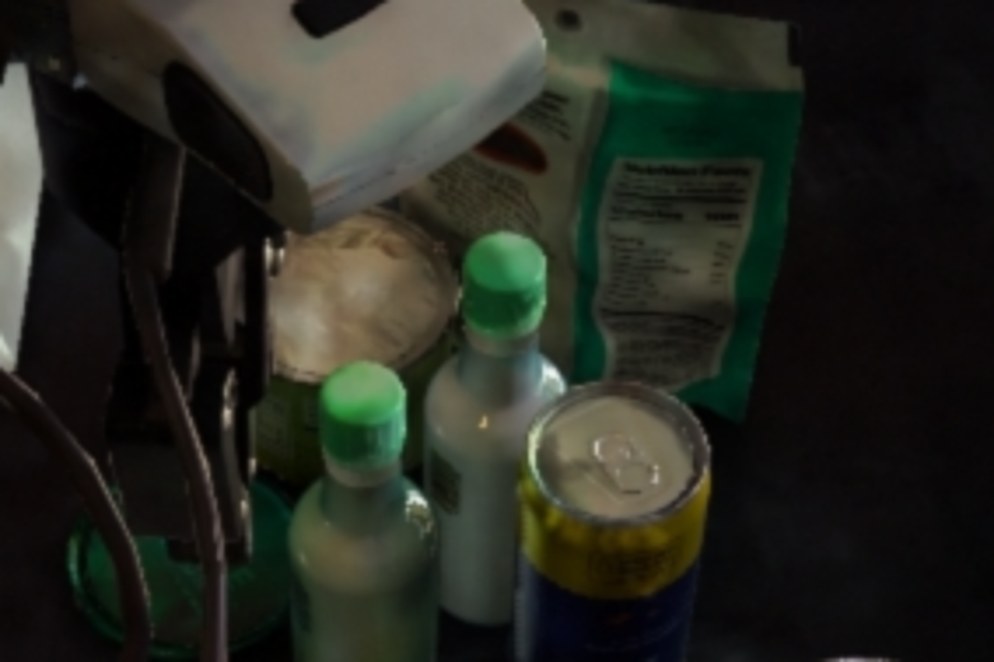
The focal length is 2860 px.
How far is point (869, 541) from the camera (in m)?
1.007
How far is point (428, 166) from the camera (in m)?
0.567
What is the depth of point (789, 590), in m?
0.996
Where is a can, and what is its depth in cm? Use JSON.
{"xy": [617, 660], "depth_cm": 89.1}
